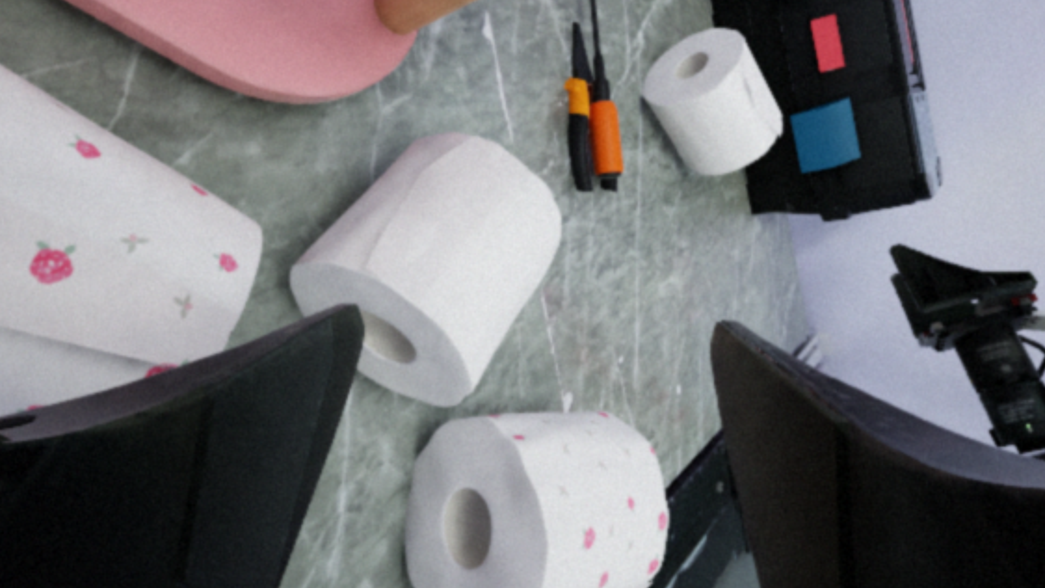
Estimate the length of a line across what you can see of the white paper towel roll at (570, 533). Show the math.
Real size ≈ 14.8 cm
Endpoints: (405, 538), (667, 531)
Apparent size = √((667 - 405)² + (538 - 531)²) = 262 px
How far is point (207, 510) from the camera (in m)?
0.09
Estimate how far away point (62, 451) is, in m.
0.06
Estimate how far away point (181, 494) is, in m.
0.08
